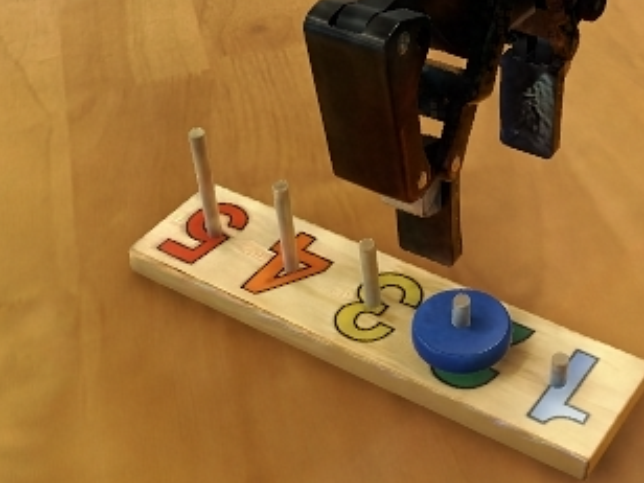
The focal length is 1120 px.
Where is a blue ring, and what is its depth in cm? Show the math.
Position in the image: (433, 337)
Edges: (412, 331), (512, 331)
Span in the image = 512 - 412 = 100 px
Physical span ≈ 3.7 cm
Depth = focal length × physical span / span in the image = 1120 × 3.7 / 100 = 41.4 cm
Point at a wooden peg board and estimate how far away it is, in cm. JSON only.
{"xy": [335, 316], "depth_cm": 44.0}
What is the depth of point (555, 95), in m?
0.39
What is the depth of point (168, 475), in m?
0.40
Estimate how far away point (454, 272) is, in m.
0.47
